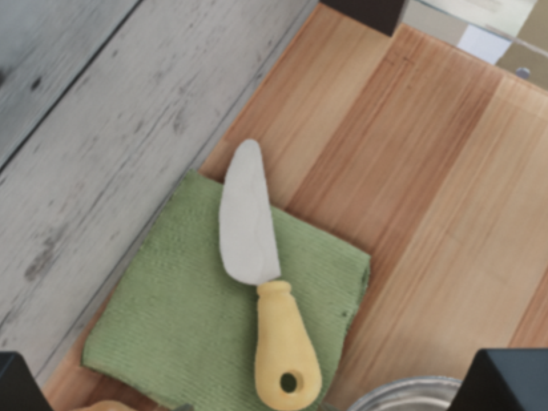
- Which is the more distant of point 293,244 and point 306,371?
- point 293,244
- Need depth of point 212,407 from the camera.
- ~21.0 cm
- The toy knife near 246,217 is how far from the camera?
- ~23.0 cm
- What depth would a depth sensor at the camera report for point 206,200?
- ~23.7 cm
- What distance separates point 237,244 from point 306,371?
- ~6.4 cm
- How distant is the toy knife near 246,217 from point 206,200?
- ~2.3 cm
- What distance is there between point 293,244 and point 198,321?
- ~5.6 cm
